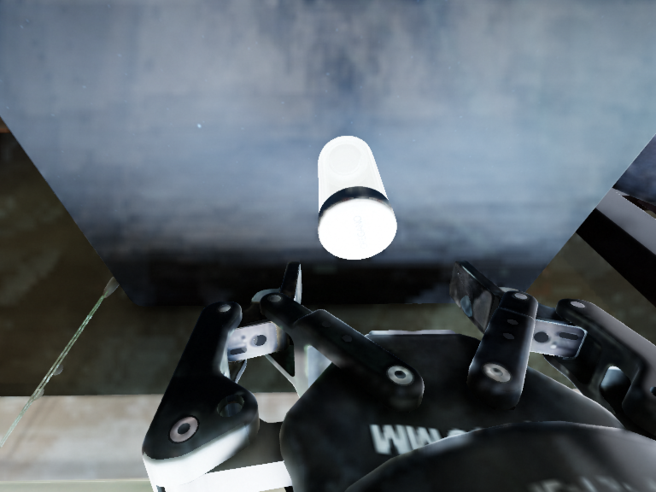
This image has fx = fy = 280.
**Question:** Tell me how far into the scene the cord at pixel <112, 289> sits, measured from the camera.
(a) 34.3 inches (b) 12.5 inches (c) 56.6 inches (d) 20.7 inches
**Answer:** b

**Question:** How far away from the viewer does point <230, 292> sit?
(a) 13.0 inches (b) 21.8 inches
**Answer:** a

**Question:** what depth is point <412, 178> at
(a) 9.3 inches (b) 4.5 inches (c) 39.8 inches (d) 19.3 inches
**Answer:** a

